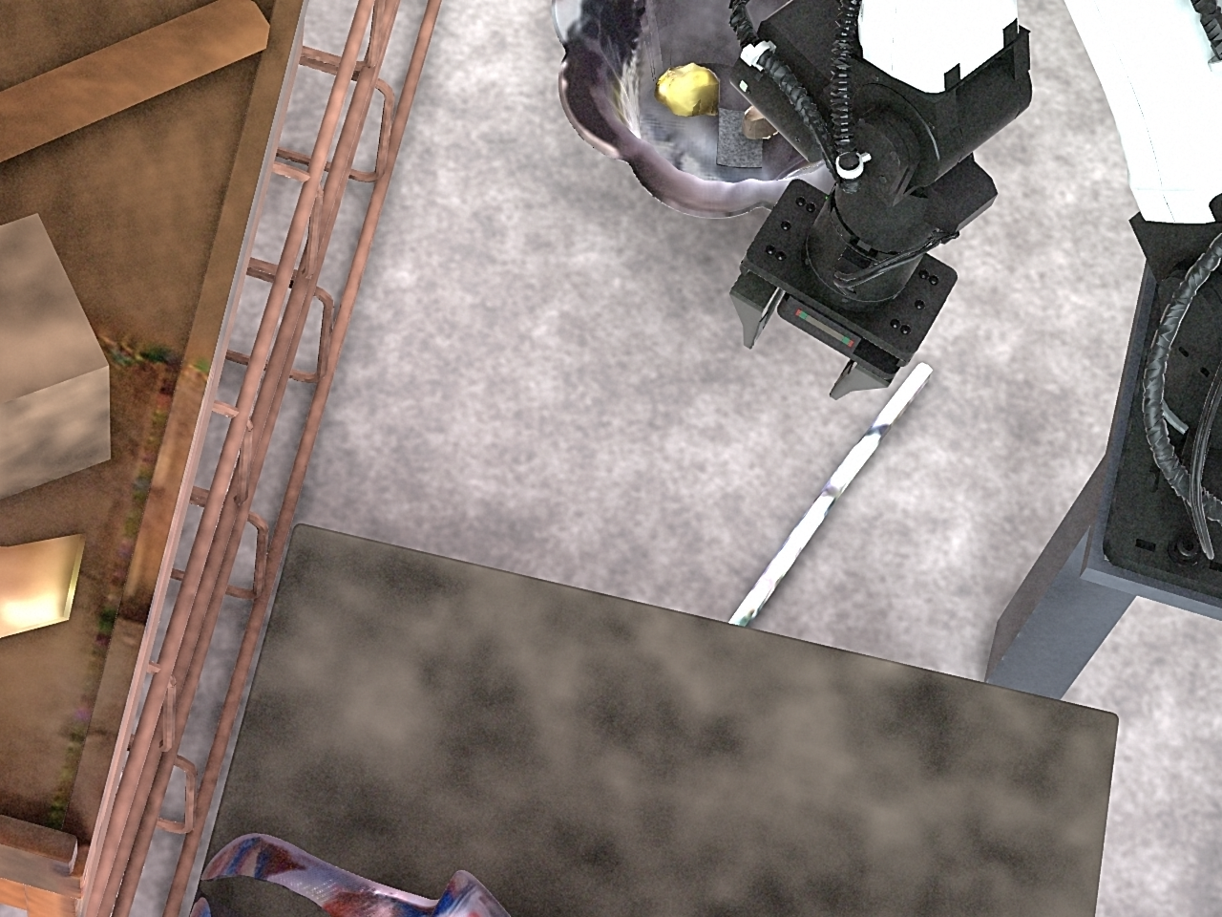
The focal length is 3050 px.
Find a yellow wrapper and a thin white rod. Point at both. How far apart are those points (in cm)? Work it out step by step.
Yellow wrapper: pixel (681, 87), depth ≈ 184.6 cm
Thin white rod: pixel (850, 470), depth ≈ 176.8 cm
Difference in the image plane ≈ 25.1 cm
Depth difference = 184.6 − 176.8 = 7.8 cm
Straight-line distance = √(difference in the image plane² + depth difference²) = √(25.1² + 7.8²) = 26.3 cm
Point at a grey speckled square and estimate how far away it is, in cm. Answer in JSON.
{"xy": [727, 143], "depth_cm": 185.7}
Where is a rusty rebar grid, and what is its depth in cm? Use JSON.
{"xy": [198, 593], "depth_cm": 155.4}
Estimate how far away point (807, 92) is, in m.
1.51
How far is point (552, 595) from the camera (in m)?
1.50
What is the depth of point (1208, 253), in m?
1.27
